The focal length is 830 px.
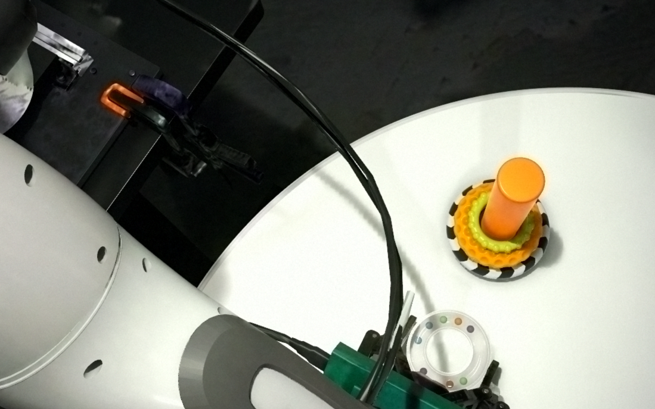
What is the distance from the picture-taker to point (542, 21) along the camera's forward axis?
6.963 feet

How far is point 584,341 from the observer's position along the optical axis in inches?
32.95

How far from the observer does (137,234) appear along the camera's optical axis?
1.316 m

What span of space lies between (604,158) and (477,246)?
186mm

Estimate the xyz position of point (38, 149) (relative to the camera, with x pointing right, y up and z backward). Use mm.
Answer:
(-334, 63, -970)

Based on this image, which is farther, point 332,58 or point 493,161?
point 332,58

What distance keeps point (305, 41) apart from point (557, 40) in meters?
0.647

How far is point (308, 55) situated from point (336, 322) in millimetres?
1391

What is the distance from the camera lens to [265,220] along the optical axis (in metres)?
0.911

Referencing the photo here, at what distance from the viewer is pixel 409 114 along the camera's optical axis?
2084mm

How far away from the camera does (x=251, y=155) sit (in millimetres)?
2095

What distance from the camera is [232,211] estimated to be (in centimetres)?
205.6

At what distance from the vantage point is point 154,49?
1011mm

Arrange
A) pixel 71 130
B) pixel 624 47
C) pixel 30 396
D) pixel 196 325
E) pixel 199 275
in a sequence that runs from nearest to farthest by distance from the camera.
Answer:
pixel 30 396 < pixel 196 325 < pixel 71 130 < pixel 199 275 < pixel 624 47

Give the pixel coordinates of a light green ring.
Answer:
(472, 227)

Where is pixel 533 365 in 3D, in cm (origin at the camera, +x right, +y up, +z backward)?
(20.7, -16.2, -83.6)

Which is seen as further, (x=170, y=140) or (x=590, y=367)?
(x=170, y=140)

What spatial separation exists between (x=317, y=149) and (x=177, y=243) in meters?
0.683
